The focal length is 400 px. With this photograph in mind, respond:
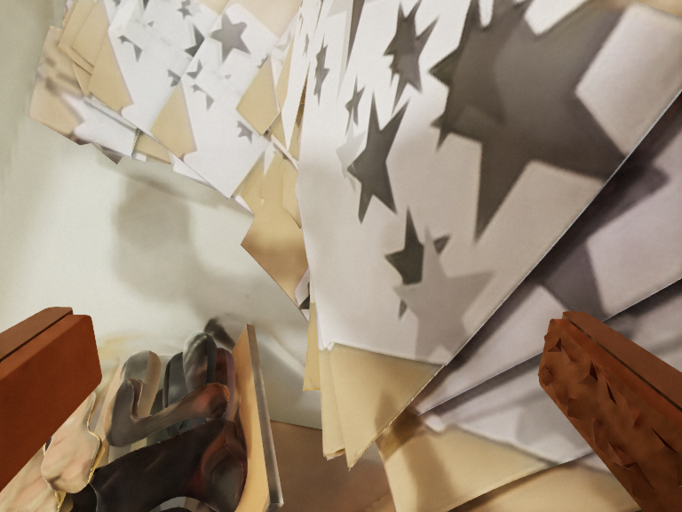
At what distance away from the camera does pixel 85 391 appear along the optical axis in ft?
0.201

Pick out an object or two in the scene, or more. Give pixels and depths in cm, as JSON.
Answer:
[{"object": "black shoe", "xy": [213, 465], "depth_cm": 58.9}, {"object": "light brown board", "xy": [250, 431], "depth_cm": 61.9}]

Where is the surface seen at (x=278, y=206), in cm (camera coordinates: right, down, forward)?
(-8.0, -6.3, 51.2)

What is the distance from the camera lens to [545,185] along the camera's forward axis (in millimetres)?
99

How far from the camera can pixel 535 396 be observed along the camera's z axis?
12.4cm

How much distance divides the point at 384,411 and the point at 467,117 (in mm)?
112

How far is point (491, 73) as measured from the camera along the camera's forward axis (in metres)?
0.110

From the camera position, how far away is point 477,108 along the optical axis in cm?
11.6

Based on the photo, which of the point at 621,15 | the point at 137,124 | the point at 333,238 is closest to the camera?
the point at 621,15

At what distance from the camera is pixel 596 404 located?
0.175 ft

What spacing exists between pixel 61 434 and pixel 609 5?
78.2 centimetres

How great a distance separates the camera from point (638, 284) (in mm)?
91

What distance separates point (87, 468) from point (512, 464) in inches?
25.35

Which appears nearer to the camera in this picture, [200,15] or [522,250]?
[522,250]

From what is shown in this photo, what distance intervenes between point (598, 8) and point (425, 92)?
63 mm

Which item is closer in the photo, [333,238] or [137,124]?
[333,238]

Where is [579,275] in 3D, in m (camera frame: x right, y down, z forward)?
(0.061, 0.005, 0.103)

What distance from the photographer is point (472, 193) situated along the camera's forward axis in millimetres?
119
